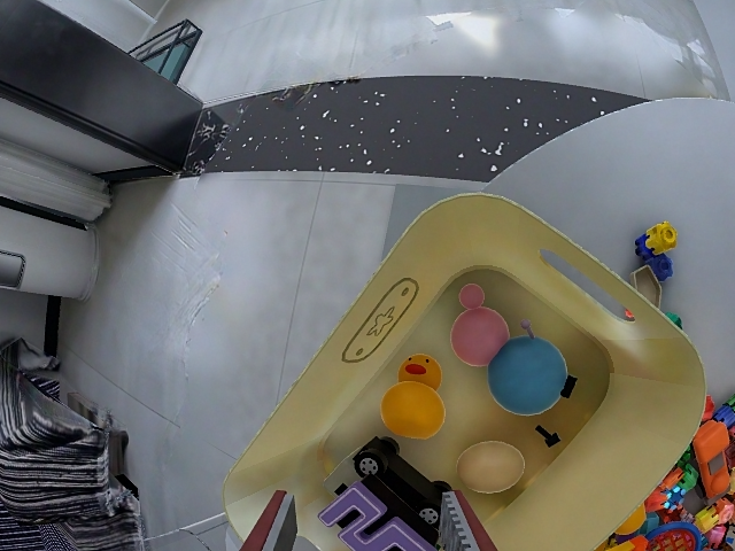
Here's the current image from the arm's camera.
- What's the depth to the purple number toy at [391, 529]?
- around 0.163 meters
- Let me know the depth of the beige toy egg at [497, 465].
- around 0.179 meters
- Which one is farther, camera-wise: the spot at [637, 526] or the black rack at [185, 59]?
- the black rack at [185, 59]
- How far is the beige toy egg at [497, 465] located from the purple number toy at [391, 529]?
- around 0.074 meters
